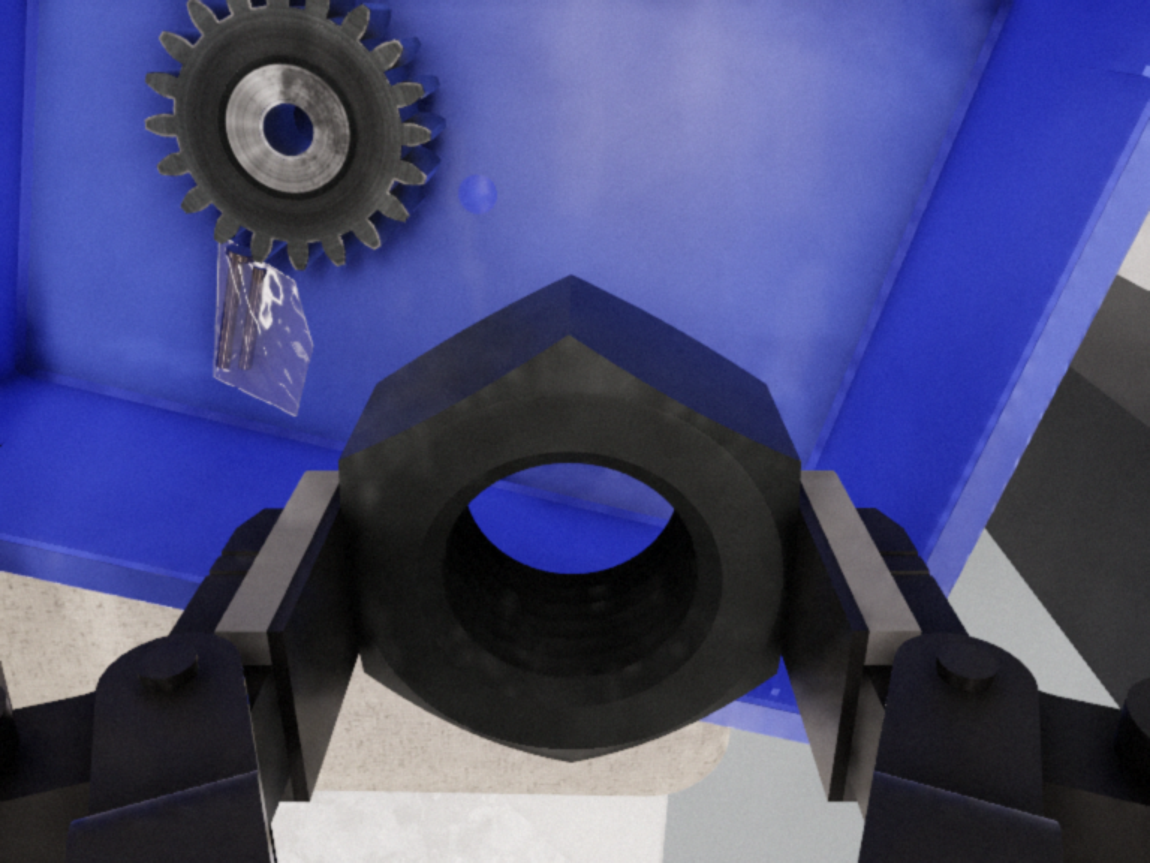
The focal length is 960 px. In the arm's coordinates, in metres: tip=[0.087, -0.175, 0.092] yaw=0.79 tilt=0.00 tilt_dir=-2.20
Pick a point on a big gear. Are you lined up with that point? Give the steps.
Big gear: at (316, 210)
Where the gripper would land: (573, 329)
Gap right in the picture ≈ -0.047 m
Gap up in the picture ≈ 0.030 m
Picture right, in the arm's axes = (cos(yaw), sin(yaw)) = (cos(0.79), sin(0.79)) = (0.704, 0.710)
Picture up, in the arm's axes = (-sin(yaw), cos(yaw)) = (-0.710, 0.704)
Move = gap right × picture right + gap up × picture up = -0.047 × (0.704, 0.710) + 0.030 × (-0.710, 0.704) = (-0.054, -0.012) m
New position = tip + move = (0.087, -0.175) + (-0.054, -0.012) = (0.033, -0.187) m
Length of the move = √((-0.054)² + (-0.012)²) = 0.055 m
Lined up (within 0.02 m)? 0.055 ≥ 0.02, so no
